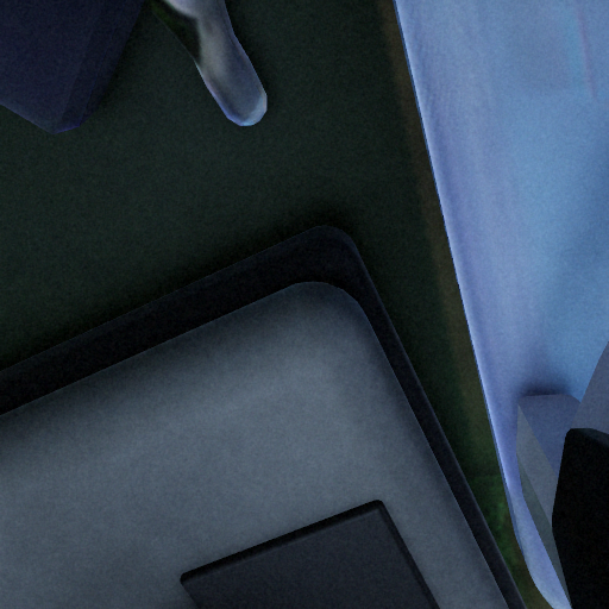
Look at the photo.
The side of the gripper that the point at (231, 554) is on is the left.
In the eye-in-hand camera, the up/down gap between the gripper's aim and the point at (231, 554) is twelve inches down.
The forward offset of the point at (312, 294) from the gripper's fingertips along the gripper's axis is fourteen inches.
Seen from the gripper's frame, the fingertips reach the point at (450, 33) by moving two inches right, two inches up and seven inches forward.
